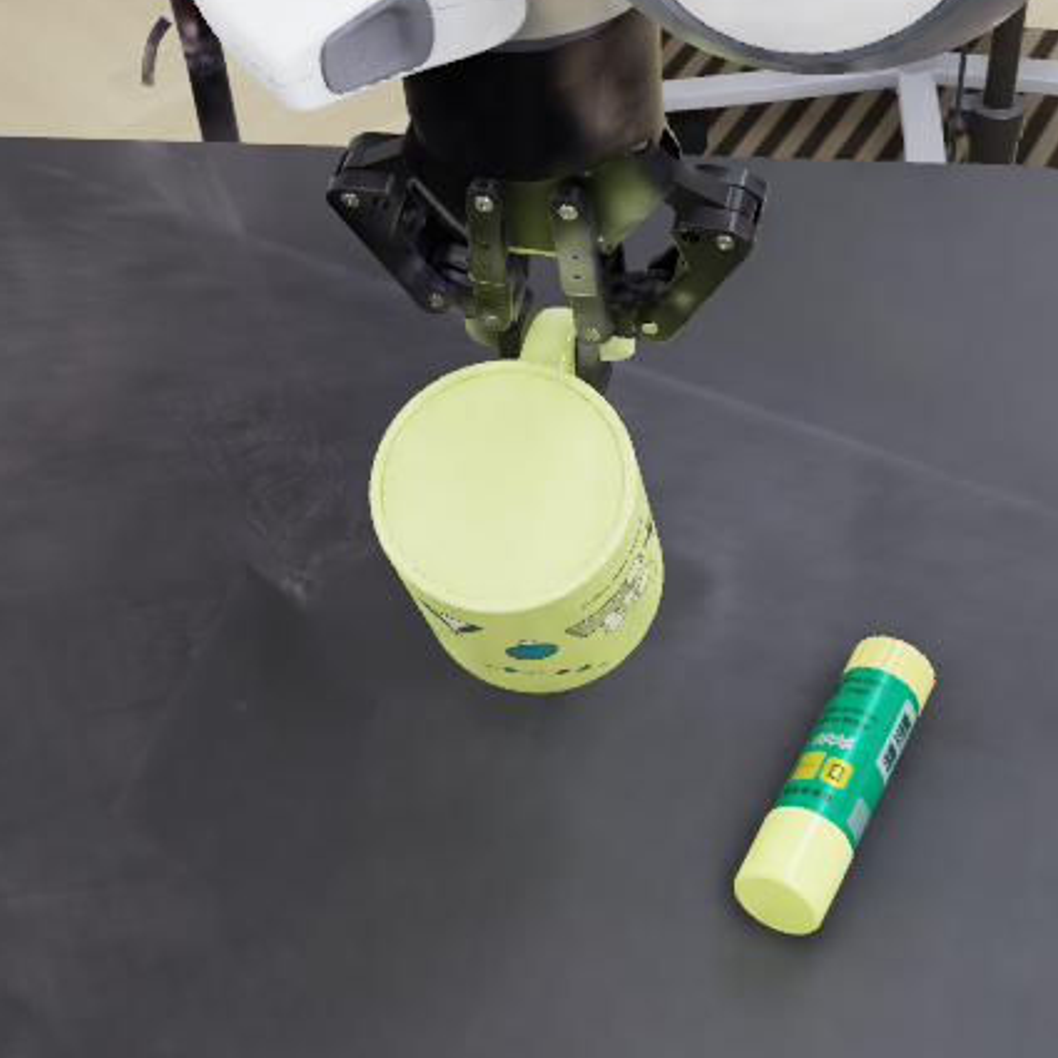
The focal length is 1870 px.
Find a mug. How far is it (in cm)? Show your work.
Location: (556, 516)
Endpoints: (397, 572), (636, 464)
Apparent size = √((636 - 397)² + (572 - 464)²) = 262 px
Physical size ≈ 8.0 cm
Distance from the camera = focal length × physical size / apparent size = 1870 × 8.0 / 262 = 57.1 cm
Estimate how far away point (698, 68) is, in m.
2.360
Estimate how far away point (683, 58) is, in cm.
238.1
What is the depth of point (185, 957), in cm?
64.2
